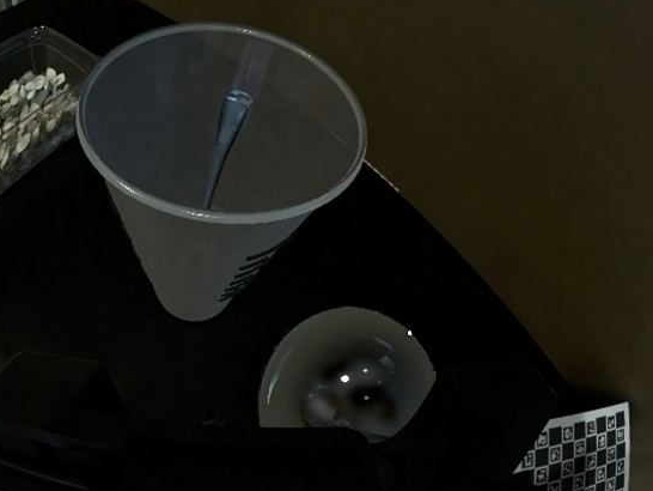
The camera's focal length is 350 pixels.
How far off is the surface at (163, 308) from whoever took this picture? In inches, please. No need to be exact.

9 in

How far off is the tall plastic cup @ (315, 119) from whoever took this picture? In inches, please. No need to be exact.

6 in

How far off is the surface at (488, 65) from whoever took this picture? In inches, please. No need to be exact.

9 in

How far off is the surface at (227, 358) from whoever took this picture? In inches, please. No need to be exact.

9 in

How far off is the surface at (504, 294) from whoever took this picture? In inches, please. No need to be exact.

14 in

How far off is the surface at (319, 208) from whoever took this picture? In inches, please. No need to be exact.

13 in

